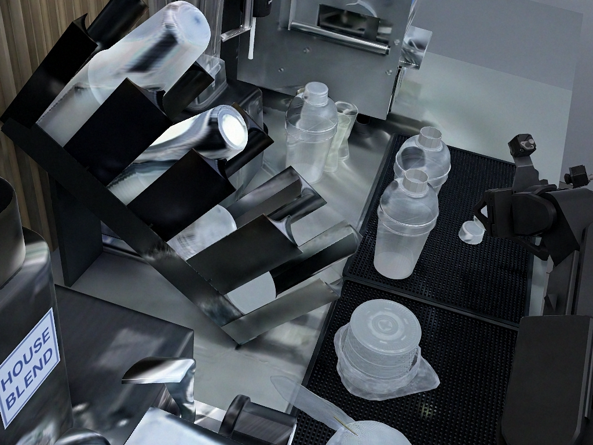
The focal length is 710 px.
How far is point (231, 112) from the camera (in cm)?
86.4
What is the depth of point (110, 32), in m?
0.893
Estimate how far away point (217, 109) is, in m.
0.842
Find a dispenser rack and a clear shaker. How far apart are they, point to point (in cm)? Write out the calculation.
Dispenser rack: pixel (90, 163), depth ≈ 89.7 cm
Clear shaker: pixel (417, 203), depth ≈ 104.7 cm
Difference in the image plane ≈ 43.9 cm
Depth difference = 104.7 - 89.7 = 15.0 cm
Distance = √(difference in the image plane² + depth difference²) = √(43.9² + 15.0²) = 46.4 cm
